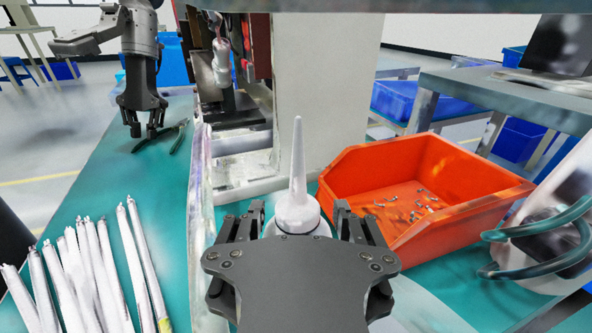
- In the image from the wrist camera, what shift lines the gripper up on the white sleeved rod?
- left 15.3 cm; down 8.1 cm
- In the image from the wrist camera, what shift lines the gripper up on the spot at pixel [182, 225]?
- left 14.1 cm; down 7.5 cm
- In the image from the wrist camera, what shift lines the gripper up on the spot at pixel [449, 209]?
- right 12.9 cm; down 1.4 cm
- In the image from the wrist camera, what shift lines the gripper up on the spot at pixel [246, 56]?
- left 6.5 cm; up 12.4 cm
